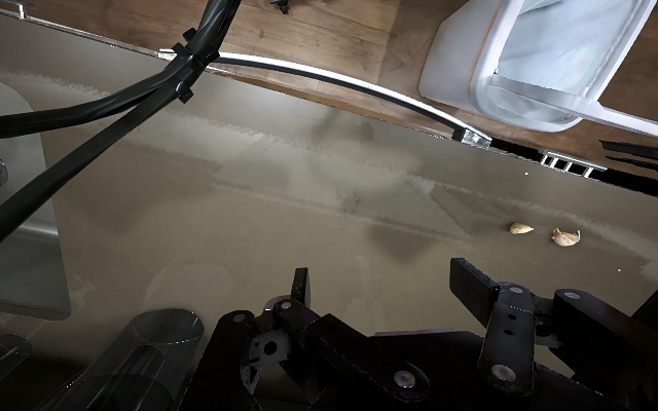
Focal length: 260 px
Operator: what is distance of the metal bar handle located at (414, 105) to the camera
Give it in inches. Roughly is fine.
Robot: 17 in.
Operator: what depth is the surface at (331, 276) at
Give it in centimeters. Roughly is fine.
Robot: 44 cm.
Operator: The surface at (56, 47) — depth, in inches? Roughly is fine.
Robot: 12 in.
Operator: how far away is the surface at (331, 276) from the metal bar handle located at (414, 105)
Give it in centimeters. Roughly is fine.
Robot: 32 cm.
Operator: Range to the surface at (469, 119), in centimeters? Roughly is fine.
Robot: 121 cm.
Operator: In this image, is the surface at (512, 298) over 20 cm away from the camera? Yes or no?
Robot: No.
